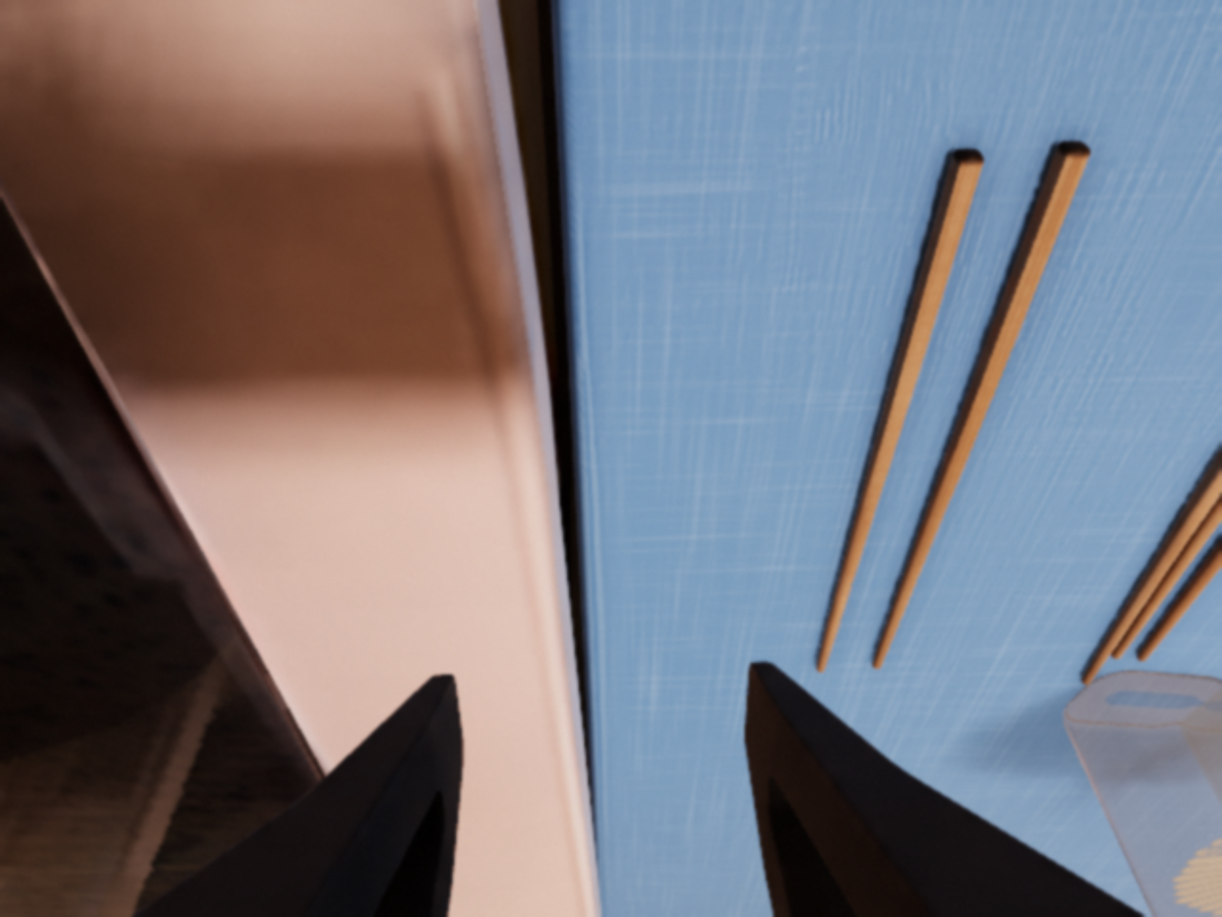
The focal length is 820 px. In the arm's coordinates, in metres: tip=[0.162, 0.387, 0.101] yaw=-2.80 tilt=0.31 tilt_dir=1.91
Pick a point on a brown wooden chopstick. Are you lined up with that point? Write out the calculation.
Brown wooden chopstick: at (898, 394)
Where the gripper would land: (590, 220)
Error right in the image: about 0.093 m
Error up in the image: about -0.056 m
Image right, in the arm's axes = (cos(yaw), sin(yaw)) = (cos(-2.80), sin(-2.80)) = (-0.942, -0.335)
Image up, in the arm's axes = (-sin(yaw), cos(yaw)) = (0.335, -0.942)
Move = error right * image right + error up * image up = 0.093 * (-0.942, -0.335) + (-0.056) * (0.335, -0.942) = (-0.106, 0.022) m
Target = tip + move = (0.162, 0.387) + (-0.106, 0.022) = (0.056, 0.409) m
Distance to move = sqrt((-0.106)^2 + 0.022^2) = 0.108 m
Lined up (within 0.02 m)? 0.108 >= 0.02, so no
